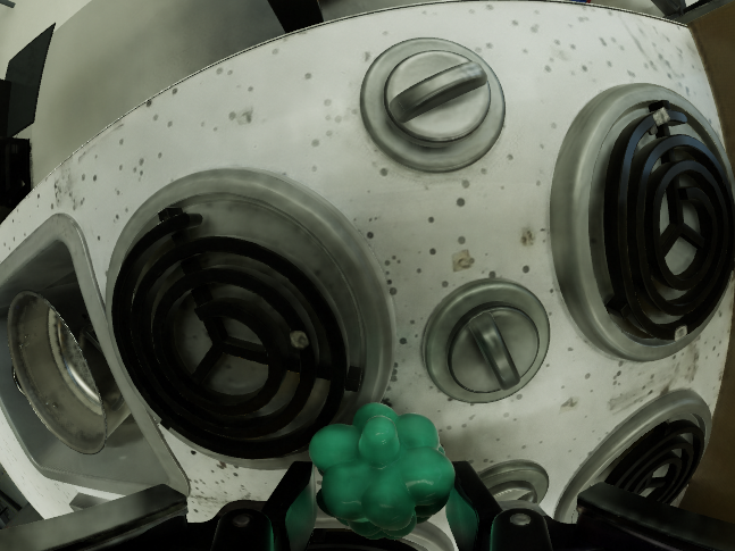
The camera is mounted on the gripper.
### What's the front-to-back distance from the surface at (160, 240) to the surface at (500, 419), relative to the camera?
a. 37mm
b. 59mm
c. 24mm
d. 92mm
c.

### the depth at the stove knob seen at (490, 332)?
a. 49mm
b. 104mm
c. 219mm
b.

### What's the depth to the surface at (392, 173)?
a. 27mm
b. 115mm
c. 56mm
d. 235mm
b.

